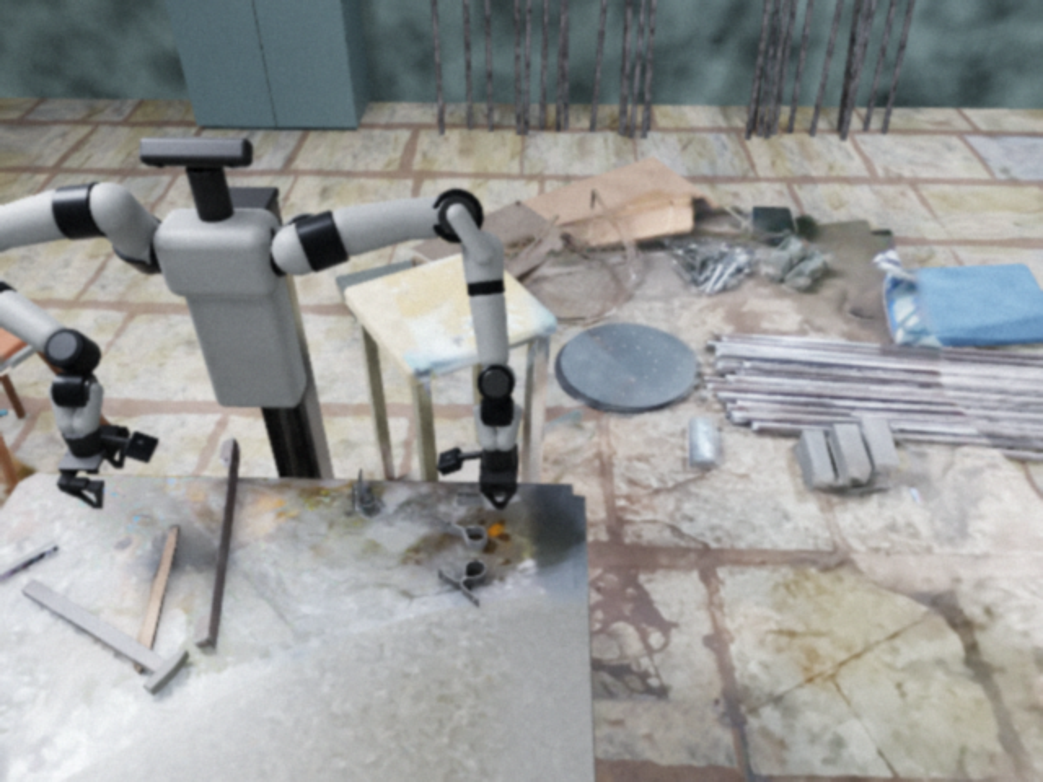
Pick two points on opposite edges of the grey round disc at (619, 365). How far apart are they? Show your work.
True size ~ 50.0 cm
Edges: (560, 365), (695, 365)
Size in pixels = 695 - 560 = 135 px
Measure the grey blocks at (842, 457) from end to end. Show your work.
True size ~ 29.7 cm
Edges: (803, 466), (894, 446)
Size in pixels = sqrt((894 - 803)**2 + (466 - 446)**2) = 93 px
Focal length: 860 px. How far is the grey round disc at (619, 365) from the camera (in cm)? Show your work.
Depth = focal length * true size / size in pixels = 860 * 50.0 / 135 = 318.5 cm
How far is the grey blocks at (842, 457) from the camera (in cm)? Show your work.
Depth = focal length * true size / size in pixels = 860 * 29.7 / 93 = 274.6 cm
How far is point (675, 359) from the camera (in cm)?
320.7
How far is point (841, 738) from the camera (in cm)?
209.0
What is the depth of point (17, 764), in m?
1.251
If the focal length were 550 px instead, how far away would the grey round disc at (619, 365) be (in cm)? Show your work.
Depth = focal length * true size / size in pixels = 550 * 50.0 / 135 = 203.7 cm
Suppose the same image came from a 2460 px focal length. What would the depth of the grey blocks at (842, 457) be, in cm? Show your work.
Depth = focal length * true size / size in pixels = 2460 * 29.7 / 93 = 785.6 cm
